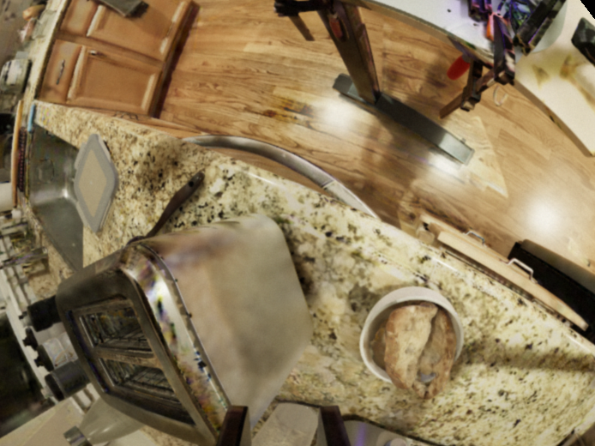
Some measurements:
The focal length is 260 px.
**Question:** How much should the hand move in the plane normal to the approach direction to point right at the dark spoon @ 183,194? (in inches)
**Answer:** left by 5.5 inches, then up by 4.9 inches

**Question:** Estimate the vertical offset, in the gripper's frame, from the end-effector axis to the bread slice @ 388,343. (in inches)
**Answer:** down by 0.7 inches

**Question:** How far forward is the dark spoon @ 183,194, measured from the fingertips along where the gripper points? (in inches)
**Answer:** around 10.6 inches

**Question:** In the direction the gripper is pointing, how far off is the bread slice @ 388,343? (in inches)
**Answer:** around 4.3 inches

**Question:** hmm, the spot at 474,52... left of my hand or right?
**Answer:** right

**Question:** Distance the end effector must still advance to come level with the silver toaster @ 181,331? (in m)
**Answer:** around 0.067 meters

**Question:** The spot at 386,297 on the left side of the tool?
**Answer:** no

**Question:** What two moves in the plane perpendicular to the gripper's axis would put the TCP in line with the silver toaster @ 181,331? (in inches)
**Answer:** left by 2.5 inches, then up by 0.4 inches

